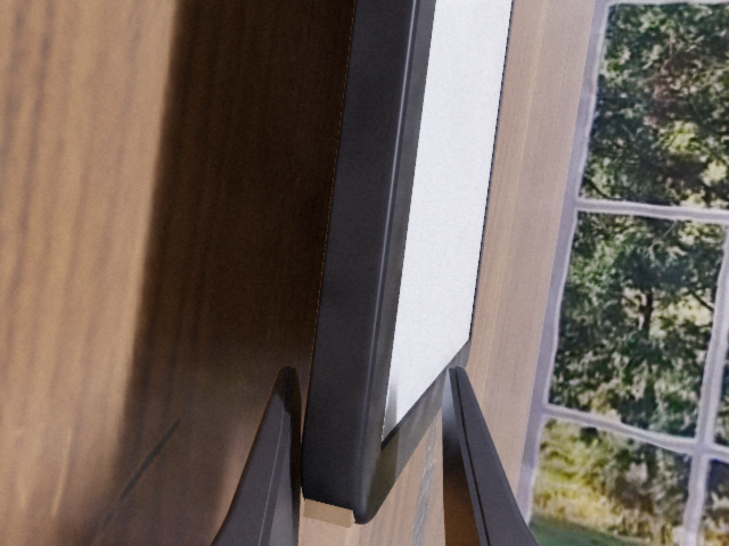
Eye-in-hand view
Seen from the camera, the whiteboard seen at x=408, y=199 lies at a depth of 9.4 centimeters.
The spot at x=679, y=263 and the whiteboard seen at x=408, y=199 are 48.4 centimeters apart.
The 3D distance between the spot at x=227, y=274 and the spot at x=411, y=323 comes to 5.8 centimeters.
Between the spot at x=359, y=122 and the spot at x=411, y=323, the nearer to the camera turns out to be the spot at x=359, y=122.
